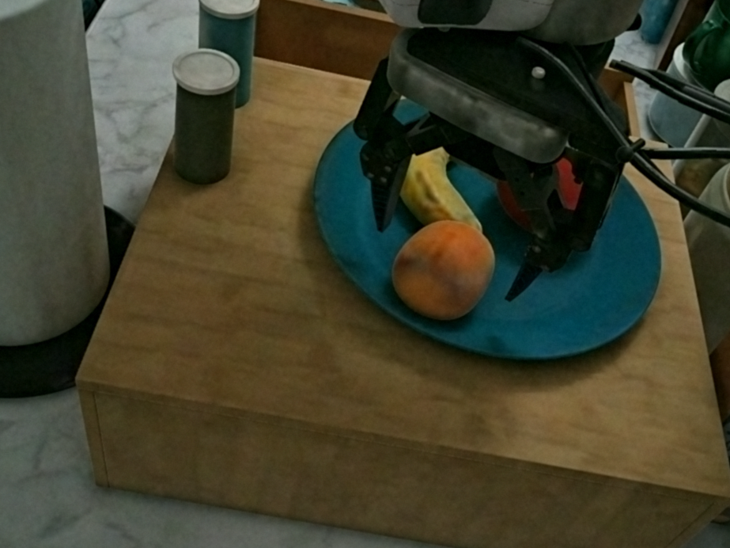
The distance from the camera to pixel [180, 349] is 50.8 centimetres.
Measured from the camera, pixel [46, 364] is 62.3 centimetres away.
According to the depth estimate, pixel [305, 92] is 68.1 centimetres from the camera.
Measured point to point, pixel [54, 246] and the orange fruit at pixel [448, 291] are 26.8 centimetres apart.
